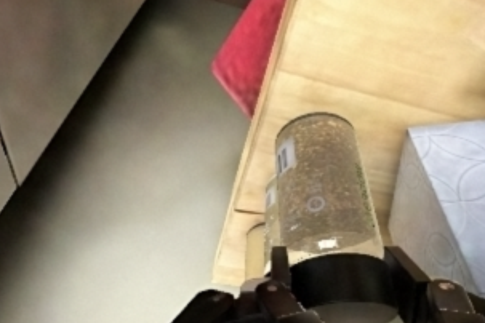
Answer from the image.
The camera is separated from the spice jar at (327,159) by 17.4 cm.
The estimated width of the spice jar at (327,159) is 4.5 cm.
